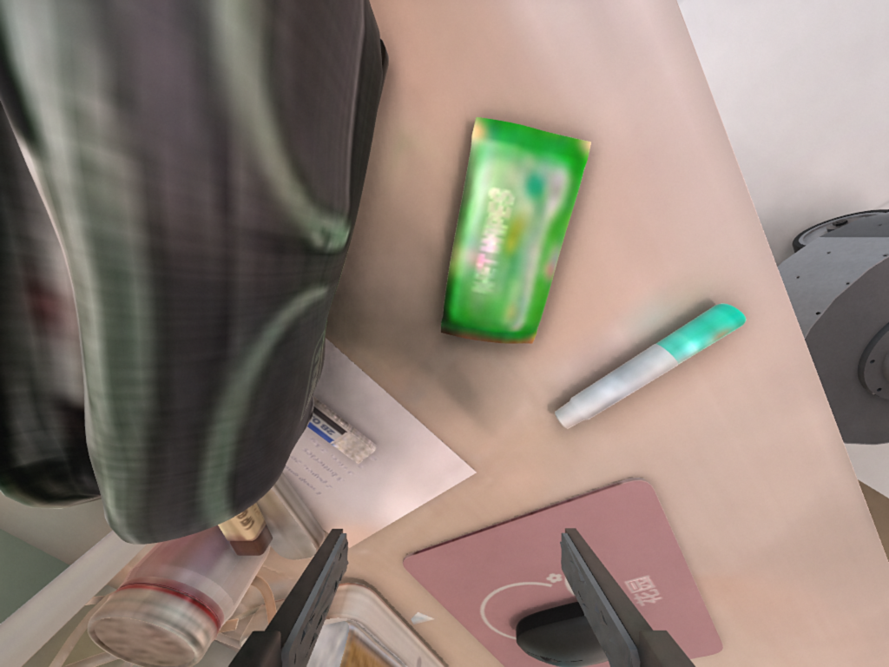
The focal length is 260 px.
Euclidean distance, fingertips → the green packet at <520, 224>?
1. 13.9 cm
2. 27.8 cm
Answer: 1
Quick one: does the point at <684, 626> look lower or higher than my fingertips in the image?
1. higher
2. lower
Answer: 2
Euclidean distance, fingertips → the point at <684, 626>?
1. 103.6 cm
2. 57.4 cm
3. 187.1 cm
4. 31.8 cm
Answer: 4
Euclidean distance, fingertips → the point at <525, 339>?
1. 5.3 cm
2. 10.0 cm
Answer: 2
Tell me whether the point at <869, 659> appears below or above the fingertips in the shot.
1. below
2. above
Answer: 1
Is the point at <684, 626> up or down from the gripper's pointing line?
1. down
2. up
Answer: 1
